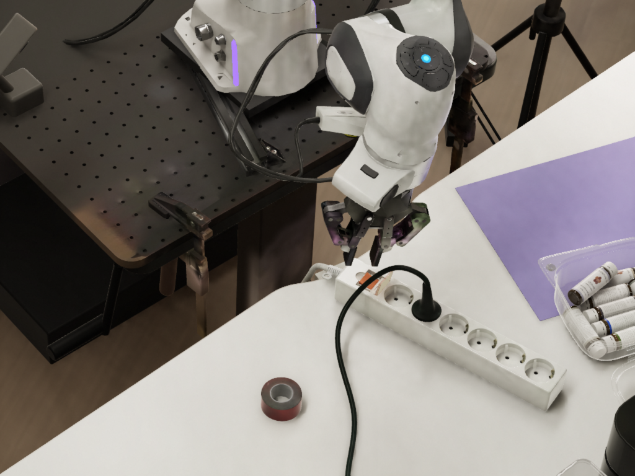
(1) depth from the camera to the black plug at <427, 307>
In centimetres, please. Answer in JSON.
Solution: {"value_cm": 238}
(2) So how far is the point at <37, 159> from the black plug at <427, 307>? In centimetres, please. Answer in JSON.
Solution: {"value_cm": 59}
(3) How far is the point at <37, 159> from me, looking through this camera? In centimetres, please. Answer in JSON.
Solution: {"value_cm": 256}
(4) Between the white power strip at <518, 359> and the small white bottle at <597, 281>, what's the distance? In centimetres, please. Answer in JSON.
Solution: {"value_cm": 16}
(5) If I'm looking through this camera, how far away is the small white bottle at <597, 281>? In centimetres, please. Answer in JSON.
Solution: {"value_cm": 244}
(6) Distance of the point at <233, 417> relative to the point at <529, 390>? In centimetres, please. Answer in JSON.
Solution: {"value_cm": 38}
